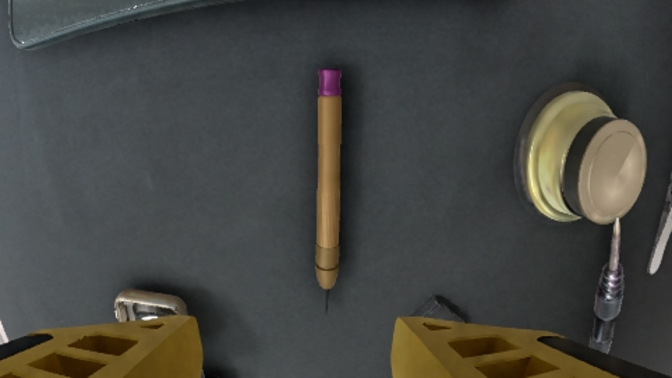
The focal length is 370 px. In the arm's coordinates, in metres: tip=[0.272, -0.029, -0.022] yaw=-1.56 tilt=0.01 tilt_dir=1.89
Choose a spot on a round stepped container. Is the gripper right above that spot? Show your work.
Round stepped container: pixel (583, 169)
Where the gripper would land: (301, 231)
Gap right in the picture ≈ 0.096 m
Gap up in the picture ≈ 0.032 m
Picture right, in the arm's axes = (cos(yaw), sin(yaw)) = (cos(-1.56), sin(-1.56)) = (0.011, -1.000)
Picture up, in the arm's axes = (-sin(yaw), cos(yaw)) = (1.000, 0.011)
Move = gap right · picture right + gap up · picture up = 0.096 · (0.011, -1.000) + 0.032 · (1.000, 0.011) = (0.033, -0.096) m
Target = tip + move = (0.272, -0.029) + (0.033, -0.096) = (0.305, -0.125) m
Length of the move = √(0.033² + (-0.096)²) = 0.102 m
Lined up (within 0.02 m)? 0.102 ≥ 0.02, so no
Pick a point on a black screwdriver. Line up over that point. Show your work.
Black screwdriver: pixel (609, 303)
Where the gripper would land: (301, 231)
Gap right in the picture ≈ 0.138 m
Gap up in the picture ≈ -0.028 m
Picture right, in the arm's axes = (cos(yaw), sin(yaw)) = (cos(-1.56), sin(-1.56)) = (0.011, -1.000)
Picture up, in the arm's axes = (-sin(yaw), cos(yaw)) = (1.000, 0.011)
Move = gap right · picture right + gap up · picture up = 0.138 · (0.011, -1.000) + (-0.028) · (1.000, 0.011) = (-0.026, -0.138) m
Target = tip + move = (0.272, -0.029) + (-0.026, -0.138) = (0.246, -0.167) m
Length of the move = √((-0.026)² + (-0.138)²) = 0.140 m
Already lined up (within 0.02 m)? 0.140 ≥ 0.02, so no
